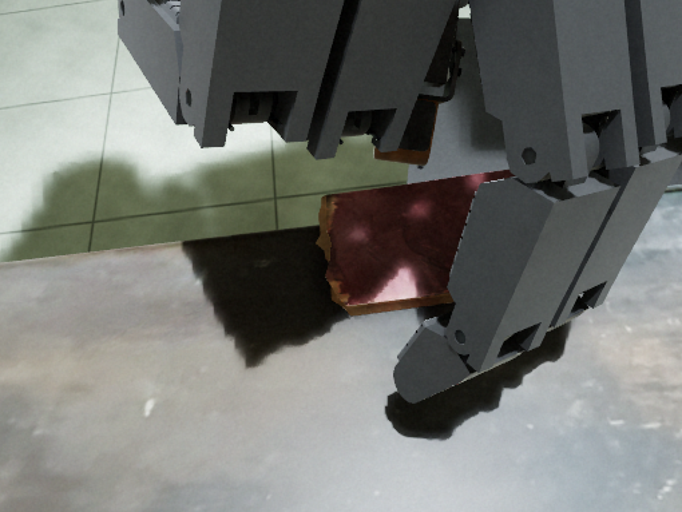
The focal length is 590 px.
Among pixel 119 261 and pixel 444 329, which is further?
pixel 119 261

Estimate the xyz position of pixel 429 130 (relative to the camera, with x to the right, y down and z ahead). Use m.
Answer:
(0.038, -0.054, 0.258)

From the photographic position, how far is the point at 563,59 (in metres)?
0.119

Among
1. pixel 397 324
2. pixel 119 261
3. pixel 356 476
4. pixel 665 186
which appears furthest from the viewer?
pixel 119 261

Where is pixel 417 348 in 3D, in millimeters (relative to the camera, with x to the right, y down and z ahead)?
(22, 27, 173)

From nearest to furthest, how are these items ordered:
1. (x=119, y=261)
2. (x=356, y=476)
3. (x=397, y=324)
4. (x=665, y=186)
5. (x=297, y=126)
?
(x=297, y=126)
(x=665, y=186)
(x=356, y=476)
(x=397, y=324)
(x=119, y=261)

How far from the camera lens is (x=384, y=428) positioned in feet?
0.684

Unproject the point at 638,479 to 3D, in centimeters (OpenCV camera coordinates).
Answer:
(9.6, 7.2, 19.6)

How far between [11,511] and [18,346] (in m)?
0.064

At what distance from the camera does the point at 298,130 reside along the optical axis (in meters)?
0.130

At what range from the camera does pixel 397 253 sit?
0.781ft

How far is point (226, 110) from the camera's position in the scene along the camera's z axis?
4.59 inches

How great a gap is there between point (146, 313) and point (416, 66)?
15.5 cm

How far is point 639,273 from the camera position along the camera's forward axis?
23.5 centimetres

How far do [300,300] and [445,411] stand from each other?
0.230ft

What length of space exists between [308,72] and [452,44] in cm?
15.3

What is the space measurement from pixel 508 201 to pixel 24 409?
192 mm

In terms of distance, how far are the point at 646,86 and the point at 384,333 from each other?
12.5 centimetres

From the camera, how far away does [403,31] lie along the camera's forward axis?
0.418 ft

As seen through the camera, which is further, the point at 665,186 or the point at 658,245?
the point at 658,245

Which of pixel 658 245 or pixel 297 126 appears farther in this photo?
pixel 658 245

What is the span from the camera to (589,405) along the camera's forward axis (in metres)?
0.209

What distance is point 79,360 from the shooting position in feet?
0.750
